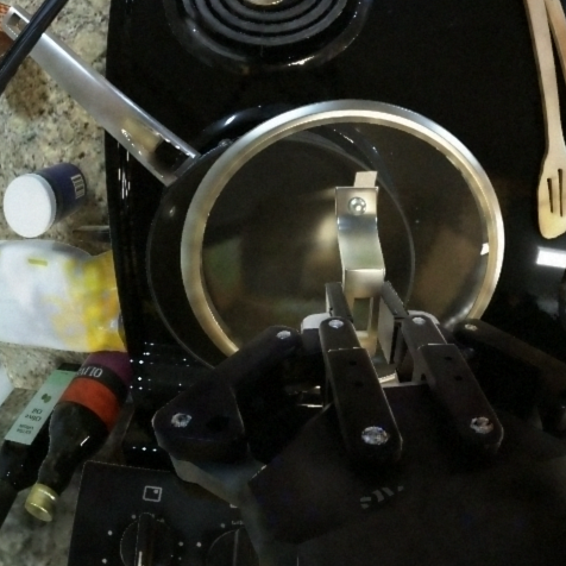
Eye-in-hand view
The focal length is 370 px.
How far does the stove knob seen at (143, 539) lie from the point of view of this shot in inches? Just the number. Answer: 8
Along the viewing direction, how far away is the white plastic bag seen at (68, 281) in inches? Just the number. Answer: 14
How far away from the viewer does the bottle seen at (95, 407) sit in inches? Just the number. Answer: 14
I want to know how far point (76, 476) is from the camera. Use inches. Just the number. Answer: 15
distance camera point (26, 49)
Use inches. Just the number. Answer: 3
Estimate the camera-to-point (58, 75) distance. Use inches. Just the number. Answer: 7
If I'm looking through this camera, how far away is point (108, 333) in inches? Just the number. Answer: 15
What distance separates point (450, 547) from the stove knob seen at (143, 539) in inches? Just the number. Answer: 10
